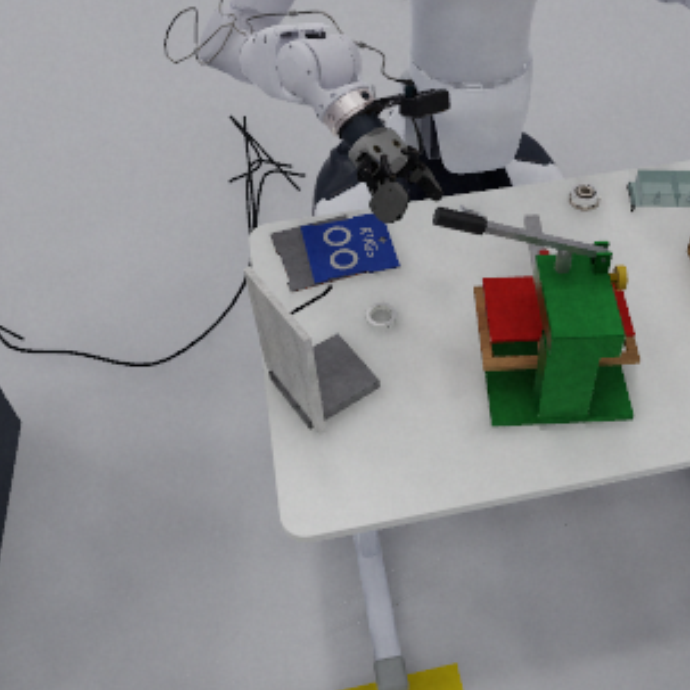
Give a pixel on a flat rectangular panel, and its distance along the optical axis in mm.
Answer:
(349, 237), 1481 mm

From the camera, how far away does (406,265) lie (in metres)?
1.442

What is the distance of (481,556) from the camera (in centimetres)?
183.7

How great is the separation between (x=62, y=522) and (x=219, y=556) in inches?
14.23

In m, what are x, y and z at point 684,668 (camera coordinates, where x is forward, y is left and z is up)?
(1.655, -0.639, -0.605)

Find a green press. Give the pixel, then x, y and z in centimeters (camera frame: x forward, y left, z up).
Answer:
(549, 319), at (110.8, -26.2, 3.3)

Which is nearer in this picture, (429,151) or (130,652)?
(429,151)

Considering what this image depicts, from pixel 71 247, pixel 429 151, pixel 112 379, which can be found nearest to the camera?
pixel 429 151

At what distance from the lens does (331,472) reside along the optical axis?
121.2 centimetres

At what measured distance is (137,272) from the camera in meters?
2.457

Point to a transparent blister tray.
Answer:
[668, 194]

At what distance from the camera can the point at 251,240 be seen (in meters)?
1.505

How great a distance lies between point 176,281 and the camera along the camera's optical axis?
242.2 cm

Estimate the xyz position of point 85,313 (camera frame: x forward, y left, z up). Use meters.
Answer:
(2.378, 0.672, 0.089)

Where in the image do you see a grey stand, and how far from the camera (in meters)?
(313, 395), 1.167 meters

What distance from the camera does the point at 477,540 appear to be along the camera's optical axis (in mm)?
1860

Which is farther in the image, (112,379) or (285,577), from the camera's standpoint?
(112,379)

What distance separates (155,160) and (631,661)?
77.02 inches

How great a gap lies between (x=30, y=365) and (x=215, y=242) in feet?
1.899

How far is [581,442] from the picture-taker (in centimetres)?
120.6

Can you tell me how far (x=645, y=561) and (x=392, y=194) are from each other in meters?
1.075
